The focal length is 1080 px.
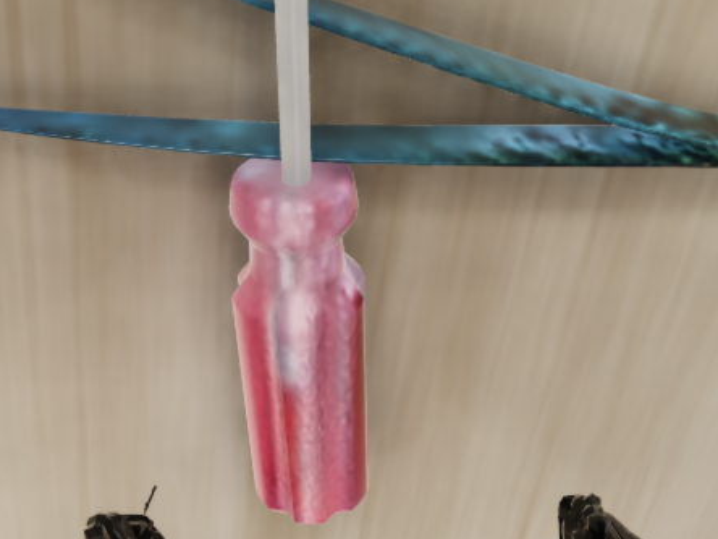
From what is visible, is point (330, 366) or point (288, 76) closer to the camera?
point (288, 76)

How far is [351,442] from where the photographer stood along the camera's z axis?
0.445ft

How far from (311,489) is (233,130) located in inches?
1.89

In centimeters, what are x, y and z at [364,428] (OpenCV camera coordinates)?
(0.1, 2.0, 13.8)

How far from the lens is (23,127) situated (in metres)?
0.112

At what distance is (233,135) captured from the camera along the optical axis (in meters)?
0.116

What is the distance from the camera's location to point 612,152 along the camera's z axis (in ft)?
0.399

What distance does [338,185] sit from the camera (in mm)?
114

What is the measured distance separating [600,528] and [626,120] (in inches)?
1.95

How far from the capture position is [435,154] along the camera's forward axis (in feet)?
0.387

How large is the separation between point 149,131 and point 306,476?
0.048 m

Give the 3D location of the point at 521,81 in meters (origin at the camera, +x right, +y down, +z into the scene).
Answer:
(0.017, -0.020, 0.114)

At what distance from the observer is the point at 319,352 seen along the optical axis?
4.85 inches

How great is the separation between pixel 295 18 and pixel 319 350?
0.128 ft

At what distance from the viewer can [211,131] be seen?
11.6 centimetres

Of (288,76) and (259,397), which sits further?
(259,397)

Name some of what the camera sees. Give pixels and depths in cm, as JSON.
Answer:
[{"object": "tweezers", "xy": [667, 143], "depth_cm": 12.5}, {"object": "red handle screwdriver", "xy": [304, 384], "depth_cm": 12.5}]
